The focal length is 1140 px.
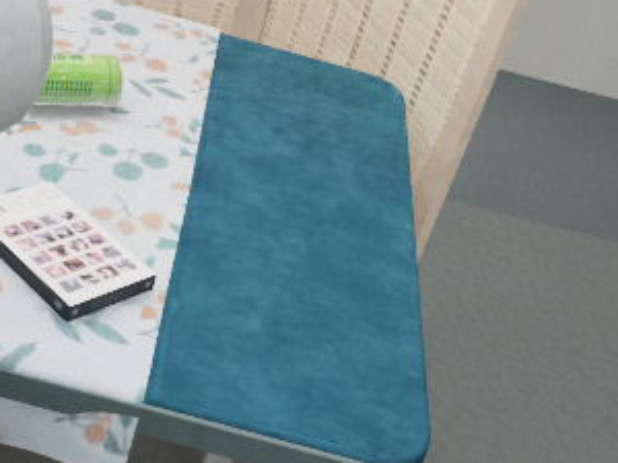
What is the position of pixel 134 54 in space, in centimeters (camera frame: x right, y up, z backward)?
(-20.6, 21.0, -133.0)

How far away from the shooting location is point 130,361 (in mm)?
889

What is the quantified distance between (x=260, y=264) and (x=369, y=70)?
21.34 inches

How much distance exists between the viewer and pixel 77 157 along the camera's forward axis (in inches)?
43.73

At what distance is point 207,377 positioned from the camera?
905 millimetres

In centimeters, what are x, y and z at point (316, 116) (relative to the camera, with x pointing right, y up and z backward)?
(0.8, 13.5, -133.8)

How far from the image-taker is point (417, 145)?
1.472m

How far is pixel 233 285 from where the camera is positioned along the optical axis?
101.7cm

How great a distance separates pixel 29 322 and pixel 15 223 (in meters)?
0.110

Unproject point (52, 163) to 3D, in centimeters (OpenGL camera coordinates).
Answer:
(-24.9, 6.6, -108.9)

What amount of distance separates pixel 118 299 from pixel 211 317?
0.082 m

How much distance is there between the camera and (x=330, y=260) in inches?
43.11

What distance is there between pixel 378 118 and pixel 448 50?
126mm

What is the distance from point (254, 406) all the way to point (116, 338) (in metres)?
0.122

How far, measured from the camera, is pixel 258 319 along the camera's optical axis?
986mm

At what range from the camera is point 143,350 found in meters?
0.904

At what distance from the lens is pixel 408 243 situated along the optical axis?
1161 millimetres

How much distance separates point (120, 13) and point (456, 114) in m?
0.437
